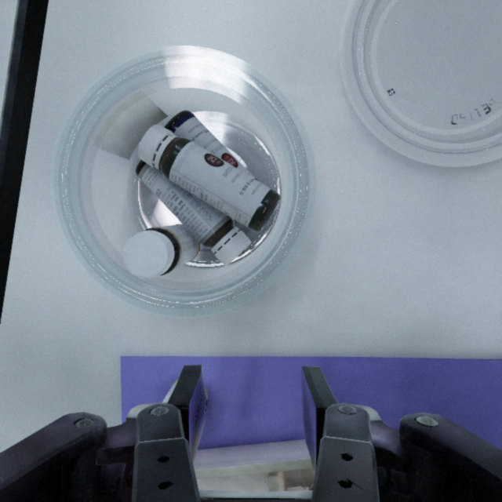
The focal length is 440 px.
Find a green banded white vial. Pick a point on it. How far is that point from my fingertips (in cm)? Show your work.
Where the fingertips would meet: at (254, 390), depth ~ 16.4 cm
Green banded white vial: at (251, 202), depth ~ 22.2 cm
Ahead = object depth - fingertip depth = 22.2 - 16.4 = 5.8 cm
Right of the fingertips ~ -0.1 cm
Down from the fingertips ~ -7.7 cm
Distance = sqrt(ahead**2 + right**2 + down**2) = sqrt(5.8**2 + (-0.1)**2 + (-7.7)**2) = 9.6 cm
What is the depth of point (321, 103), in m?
0.264
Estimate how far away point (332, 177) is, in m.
0.268
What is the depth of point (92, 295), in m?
0.282
